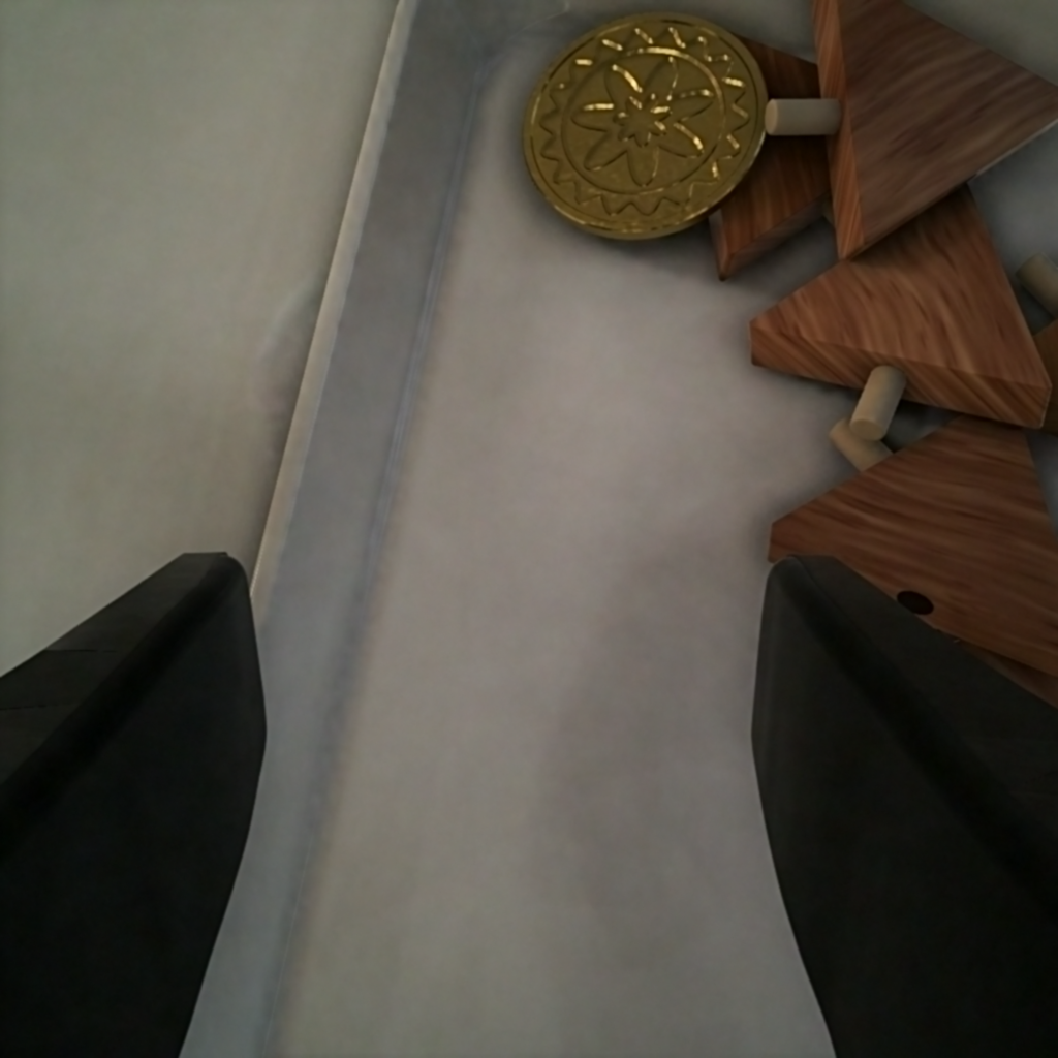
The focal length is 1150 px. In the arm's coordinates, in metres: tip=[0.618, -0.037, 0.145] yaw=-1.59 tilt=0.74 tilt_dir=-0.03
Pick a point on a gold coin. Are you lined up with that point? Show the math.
Gold coin: at (651, 146)
Spot straight below the gripper: (514, 730)
Error right in the picture ~ 0.022 m
Error up in the picture ~ 0.090 m
Picture right, in the arm's axes = (cos(yaw), sin(yaw)) = (cos(-1.59), sin(-1.59)) = (-0.019, -1.000)
Picture up, in the arm's axes = (-sin(yaw), cos(yaw)) = (1.000, -0.019)
Move = error right * picture right + error up * picture up = 0.022 * (-0.019, -1.000) + 0.090 * (1.000, -0.019) = (0.090, -0.024) m
New position = tip + move = (0.618, -0.037) + (0.090, -0.024) = (0.708, -0.061) m
Distance to move = sqrt(0.090**2 + (-0.024)**2) = 0.093 m
Lined up (within 0.02 m)? 0.093 >= 0.02, so no
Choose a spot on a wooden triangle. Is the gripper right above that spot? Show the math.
Wooden triangle: at (906, 125)
Spot straight below the gripper: (514, 730)
Error right in the picture ~ 0.059 m
Error up in the picture ~ 0.088 m
Picture right, in the arm's axes = (cos(yaw), sin(yaw)) = (cos(-1.59), sin(-1.59)) = (-0.019, -1.000)
Picture up, in the arm's axes = (-sin(yaw), cos(yaw)) = (1.000, -0.019)
Move = error right * picture right + error up * picture up = 0.059 * (-0.019, -1.000) + 0.088 * (1.000, -0.019) = (0.087, -0.061) m
New position = tip + move = (0.618, -0.037) + (0.087, -0.061) = (0.705, -0.098) m
Distance to move = sqrt(0.087**2 + (-0.061)**2) = 0.106 m
Lined up (within 0.02 m)? 0.106 >= 0.02, so no
